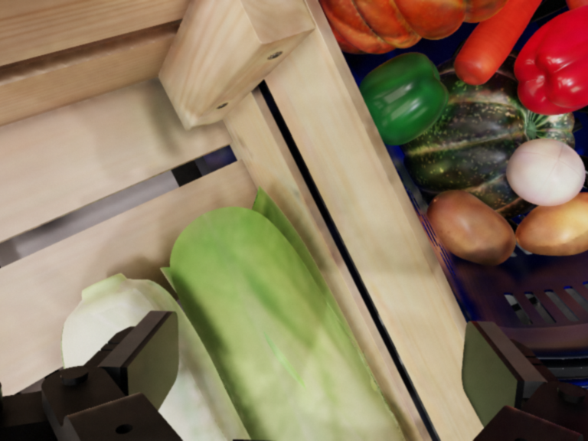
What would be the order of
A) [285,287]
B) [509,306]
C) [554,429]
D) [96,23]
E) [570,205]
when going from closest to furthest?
[554,429] → [96,23] → [285,287] → [509,306] → [570,205]

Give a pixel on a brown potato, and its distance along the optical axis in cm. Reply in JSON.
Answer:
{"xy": [571, 236], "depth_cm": 40.2}

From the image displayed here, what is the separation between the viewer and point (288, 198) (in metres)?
0.297

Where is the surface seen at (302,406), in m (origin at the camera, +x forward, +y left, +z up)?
(0.254, -0.005, -0.098)

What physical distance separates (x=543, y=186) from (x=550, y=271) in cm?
7.8

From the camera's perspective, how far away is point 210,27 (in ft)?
0.712

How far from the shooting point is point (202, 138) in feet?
1.044

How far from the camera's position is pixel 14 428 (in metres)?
0.093

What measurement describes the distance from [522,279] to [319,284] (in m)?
0.228

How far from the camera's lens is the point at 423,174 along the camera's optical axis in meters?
0.472

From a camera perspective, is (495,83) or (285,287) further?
(495,83)

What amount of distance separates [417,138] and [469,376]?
362 mm

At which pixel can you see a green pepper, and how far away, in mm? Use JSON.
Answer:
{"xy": [409, 93], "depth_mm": 403}

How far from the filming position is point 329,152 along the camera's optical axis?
23.5 cm

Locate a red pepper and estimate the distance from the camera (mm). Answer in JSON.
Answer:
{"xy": [581, 40], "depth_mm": 366}

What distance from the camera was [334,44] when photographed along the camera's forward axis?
20.3 centimetres

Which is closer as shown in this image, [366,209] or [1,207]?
[366,209]

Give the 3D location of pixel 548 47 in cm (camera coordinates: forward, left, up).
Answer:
(37.3, -20.2, 13.7)

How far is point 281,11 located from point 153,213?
0.508ft

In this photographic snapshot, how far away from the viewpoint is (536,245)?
0.418 m
